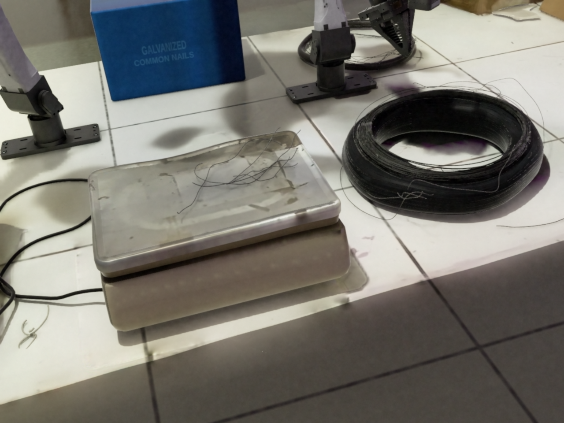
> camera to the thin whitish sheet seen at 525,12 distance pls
Maybe 177.2 centimetres.
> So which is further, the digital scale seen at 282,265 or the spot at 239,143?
The spot at 239,143.
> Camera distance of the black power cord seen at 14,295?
It's 94.1 centimetres away.
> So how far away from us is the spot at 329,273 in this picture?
Close to 90.8 centimetres.
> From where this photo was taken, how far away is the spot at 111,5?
Somewhere near 141.1 centimetres.
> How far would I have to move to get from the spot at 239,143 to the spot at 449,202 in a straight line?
It's about 34.5 centimetres.
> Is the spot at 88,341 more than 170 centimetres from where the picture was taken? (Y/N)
N.
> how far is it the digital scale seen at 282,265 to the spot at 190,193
Close to 17.2 centimetres.
